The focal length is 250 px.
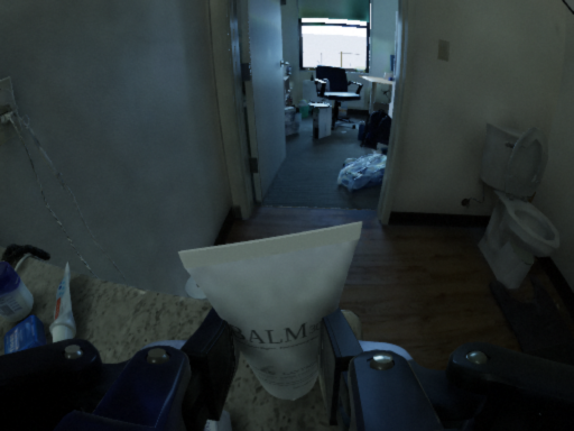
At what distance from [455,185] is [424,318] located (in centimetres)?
90.7

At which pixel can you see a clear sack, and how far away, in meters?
(355, 180), 1.958 meters

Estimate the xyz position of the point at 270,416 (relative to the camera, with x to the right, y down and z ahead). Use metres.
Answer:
(-0.009, 0.117, 0.114)

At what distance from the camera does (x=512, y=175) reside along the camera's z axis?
3.312 ft

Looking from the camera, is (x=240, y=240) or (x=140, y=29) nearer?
(x=140, y=29)

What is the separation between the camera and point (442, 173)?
1.366 metres

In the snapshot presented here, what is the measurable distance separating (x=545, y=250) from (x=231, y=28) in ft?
6.497

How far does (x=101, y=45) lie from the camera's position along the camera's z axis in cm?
42.0

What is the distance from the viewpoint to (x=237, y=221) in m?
1.699

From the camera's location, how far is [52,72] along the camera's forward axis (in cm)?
30.2

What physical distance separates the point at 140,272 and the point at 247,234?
2.989ft

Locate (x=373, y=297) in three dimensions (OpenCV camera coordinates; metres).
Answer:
(0.429, 0.407, 1.152)

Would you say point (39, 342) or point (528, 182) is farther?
point (528, 182)

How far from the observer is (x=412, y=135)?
126.0cm

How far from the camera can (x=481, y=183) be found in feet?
4.459

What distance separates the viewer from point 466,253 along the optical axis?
134.3cm

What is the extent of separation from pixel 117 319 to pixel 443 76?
1555mm

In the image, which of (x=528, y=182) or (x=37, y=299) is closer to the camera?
(x=37, y=299)

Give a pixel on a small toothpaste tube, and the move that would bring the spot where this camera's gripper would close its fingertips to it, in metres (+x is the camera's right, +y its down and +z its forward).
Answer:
[65, 318], offset (-0.173, 0.042, 0.051)

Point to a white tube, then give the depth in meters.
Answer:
(265,317), 0.062 meters
